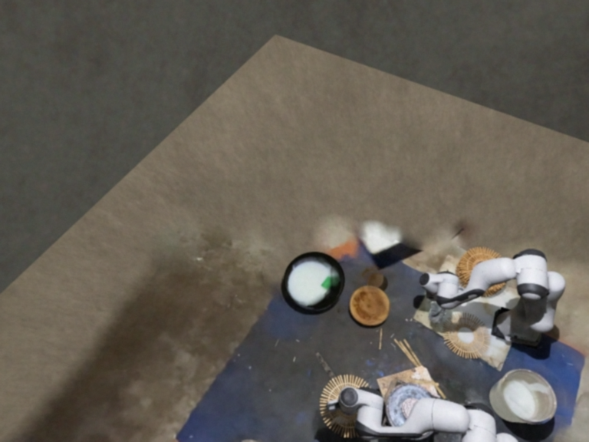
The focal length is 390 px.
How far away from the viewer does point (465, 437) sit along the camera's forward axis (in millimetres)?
1352

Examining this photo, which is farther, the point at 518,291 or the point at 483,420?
the point at 518,291

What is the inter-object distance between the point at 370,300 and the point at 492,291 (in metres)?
0.681

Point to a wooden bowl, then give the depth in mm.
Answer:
[373,307], 2227 mm

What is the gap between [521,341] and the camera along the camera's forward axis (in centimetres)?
206.0

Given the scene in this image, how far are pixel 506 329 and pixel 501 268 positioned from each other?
2.105ft

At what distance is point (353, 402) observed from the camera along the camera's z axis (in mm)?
1507

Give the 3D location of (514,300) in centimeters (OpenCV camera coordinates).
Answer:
(127.6, 45.9, 224.5)

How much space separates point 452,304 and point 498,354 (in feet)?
1.820

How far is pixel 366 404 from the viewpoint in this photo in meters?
1.524

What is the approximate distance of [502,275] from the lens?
1.609 metres

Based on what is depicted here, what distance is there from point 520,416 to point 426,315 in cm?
63.7

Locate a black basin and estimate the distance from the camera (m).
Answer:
(312, 279), 2.373 m

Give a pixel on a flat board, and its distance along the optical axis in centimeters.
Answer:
[388,383], 192.4 centimeters

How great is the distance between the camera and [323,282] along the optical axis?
2.358m

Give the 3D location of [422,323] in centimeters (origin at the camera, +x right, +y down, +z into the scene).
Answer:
(73.0, 58.6, 222.0)

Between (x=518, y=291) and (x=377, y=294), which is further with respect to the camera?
(x=377, y=294)

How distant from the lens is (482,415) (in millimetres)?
1382

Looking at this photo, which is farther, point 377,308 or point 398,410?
point 377,308

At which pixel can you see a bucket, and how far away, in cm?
(507, 397), 195.6 cm

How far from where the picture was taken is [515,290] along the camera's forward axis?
7.464 ft
